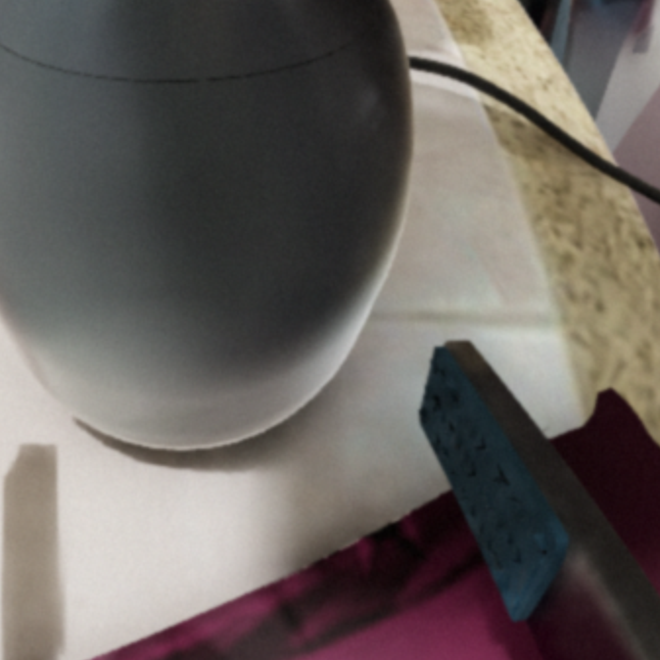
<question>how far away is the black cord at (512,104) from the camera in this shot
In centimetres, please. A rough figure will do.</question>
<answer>24 centimetres.</answer>
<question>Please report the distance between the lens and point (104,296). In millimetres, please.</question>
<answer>97 millimetres.</answer>
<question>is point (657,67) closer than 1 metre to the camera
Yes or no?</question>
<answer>Yes.</answer>
